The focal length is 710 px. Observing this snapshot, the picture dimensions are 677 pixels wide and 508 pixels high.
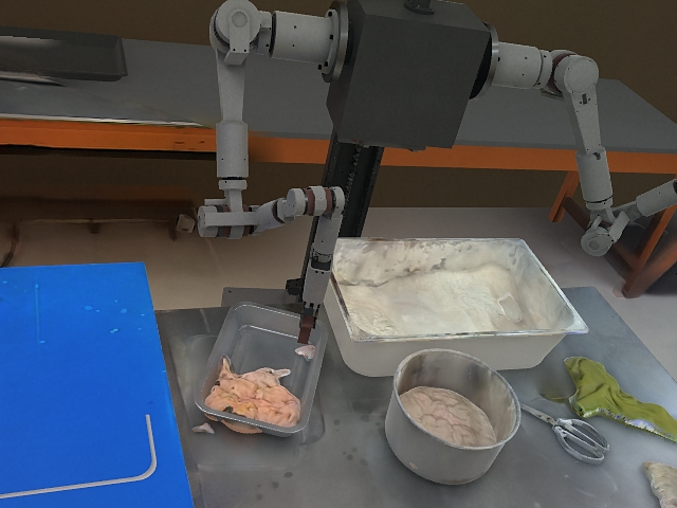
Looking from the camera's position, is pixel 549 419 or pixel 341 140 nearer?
pixel 549 419

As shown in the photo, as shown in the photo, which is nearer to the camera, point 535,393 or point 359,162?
point 535,393

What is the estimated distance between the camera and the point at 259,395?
1.342m

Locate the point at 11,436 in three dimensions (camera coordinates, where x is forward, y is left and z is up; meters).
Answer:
(1.080, 0.495, -0.276)

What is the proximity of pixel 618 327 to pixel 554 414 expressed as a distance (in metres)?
0.410

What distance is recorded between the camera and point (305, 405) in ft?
4.319

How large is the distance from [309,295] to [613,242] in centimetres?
76.3

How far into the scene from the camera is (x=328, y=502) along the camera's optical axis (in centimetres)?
121.6

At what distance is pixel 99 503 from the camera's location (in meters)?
1.026

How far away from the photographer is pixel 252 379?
4.499ft

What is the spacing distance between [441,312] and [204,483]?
680 mm

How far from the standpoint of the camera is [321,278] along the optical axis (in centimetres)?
130.8

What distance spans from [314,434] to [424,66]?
0.772 metres

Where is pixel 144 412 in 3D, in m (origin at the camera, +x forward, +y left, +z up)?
(1.167, 0.317, -0.259)

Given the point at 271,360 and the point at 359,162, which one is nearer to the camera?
the point at 271,360

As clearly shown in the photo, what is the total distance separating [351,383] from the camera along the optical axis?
4.749 ft

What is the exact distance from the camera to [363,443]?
133.0 cm
